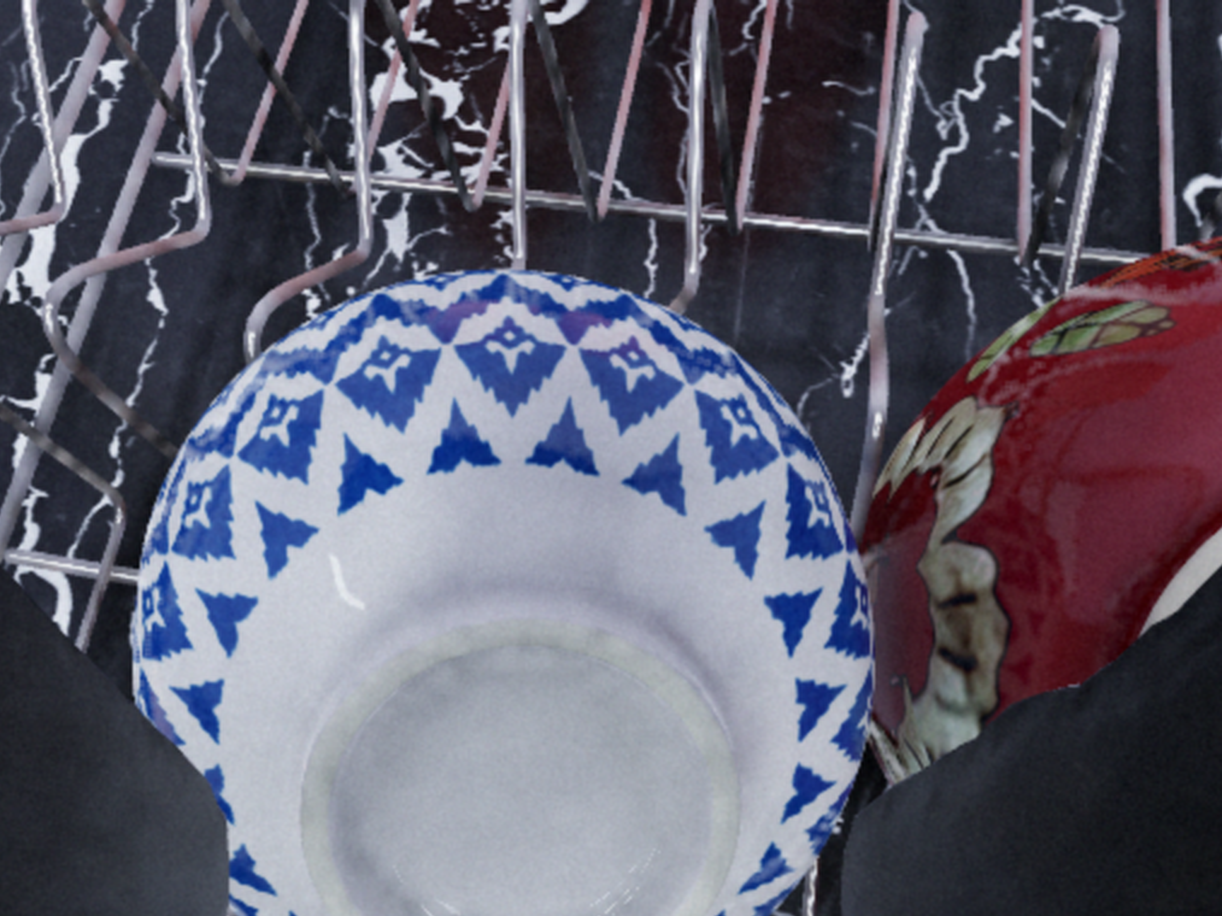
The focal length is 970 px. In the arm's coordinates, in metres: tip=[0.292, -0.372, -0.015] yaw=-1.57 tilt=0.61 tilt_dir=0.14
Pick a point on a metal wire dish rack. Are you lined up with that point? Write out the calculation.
Metal wire dish rack: at (13, 242)
Going straight down, the gripper lands at: (544, 809)
Error right in the image ~ -0.109 m
Error up in the image ~ 0.122 m
Image right, in the arm's axes = (cos(yaw), sin(yaw)) = (cos(-1.57), sin(-1.57)) = (0.001, -1.000)
Image up, in the arm's axes = (-sin(yaw), cos(yaw)) = (1.000, 0.001)
Move = error right * image right + error up * image up = -0.109 * (0.001, -1.000) + 0.122 * (1.000, 0.001) = (0.122, 0.109) m
New position = tip + move = (0.292, -0.372) + (0.122, 0.109) = (0.414, -0.263) m
Length of the move = sqrt(0.122**2 + 0.109**2) = 0.164 m
Lined up (within 0.02 m)? 0.164 >= 0.02, so no
